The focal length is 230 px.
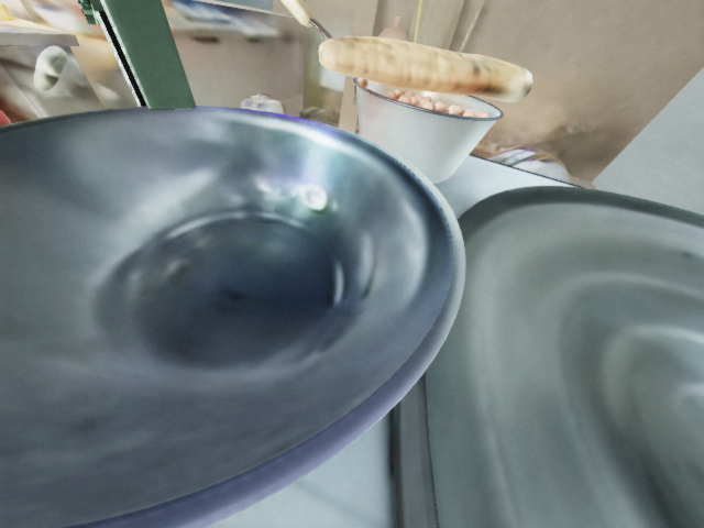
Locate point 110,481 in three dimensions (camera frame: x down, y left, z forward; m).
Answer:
(0.048, 0.053, 0.050)

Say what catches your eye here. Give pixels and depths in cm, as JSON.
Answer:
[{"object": "wooden stick", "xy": [455, 67], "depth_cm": 22.7}]

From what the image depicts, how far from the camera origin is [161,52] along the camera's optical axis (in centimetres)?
11.6

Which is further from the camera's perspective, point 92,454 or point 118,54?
point 118,54

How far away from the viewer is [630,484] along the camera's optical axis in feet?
0.384

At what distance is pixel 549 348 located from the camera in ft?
0.503

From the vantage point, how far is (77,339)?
9.8 centimetres

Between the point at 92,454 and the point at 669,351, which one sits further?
the point at 669,351

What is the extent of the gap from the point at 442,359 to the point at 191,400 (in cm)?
10.4

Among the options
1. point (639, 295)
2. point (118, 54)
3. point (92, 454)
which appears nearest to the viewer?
point (92, 454)

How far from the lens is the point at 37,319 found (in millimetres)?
94

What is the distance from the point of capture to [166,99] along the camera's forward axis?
124 mm

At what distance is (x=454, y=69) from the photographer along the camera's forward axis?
22.7 centimetres

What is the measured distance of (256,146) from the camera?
178 mm

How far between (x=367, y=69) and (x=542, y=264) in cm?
23.6

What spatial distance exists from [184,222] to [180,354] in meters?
0.099

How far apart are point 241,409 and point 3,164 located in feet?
0.494

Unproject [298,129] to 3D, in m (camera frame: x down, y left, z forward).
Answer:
(-0.103, 0.041, 0.174)
